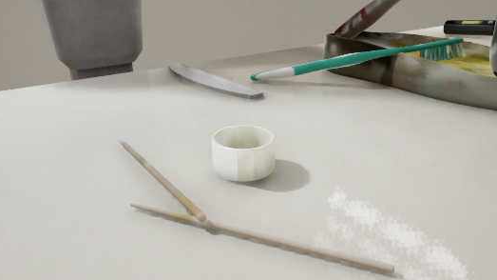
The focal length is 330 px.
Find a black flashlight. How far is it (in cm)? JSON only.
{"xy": [474, 28], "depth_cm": 57.8}
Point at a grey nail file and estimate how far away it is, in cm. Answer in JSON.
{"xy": [189, 74], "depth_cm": 36.3}
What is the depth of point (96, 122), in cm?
24.3
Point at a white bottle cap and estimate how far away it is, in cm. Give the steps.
Pixel: (244, 150)
Edge pixels: (211, 153), (274, 153)
Size in the image = 274 - 211 = 63 px
Physical size ~ 3.0 cm
Distance from the camera = focal length * physical size / size in the image = 330 * 3.0 / 63 = 15.7 cm
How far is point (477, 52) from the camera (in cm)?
30.5
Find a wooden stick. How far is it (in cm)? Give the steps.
Pixel: (260, 236)
Edge pixels: (131, 203), (394, 269)
Size in the image = sqrt((394 - 131)**2 + (269 - 203)**2) = 271 px
Physical size ~ 9.7 cm
Distance from the camera = focal length * physical size / size in the image = 330 * 9.7 / 271 = 11.8 cm
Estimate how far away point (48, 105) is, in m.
0.290
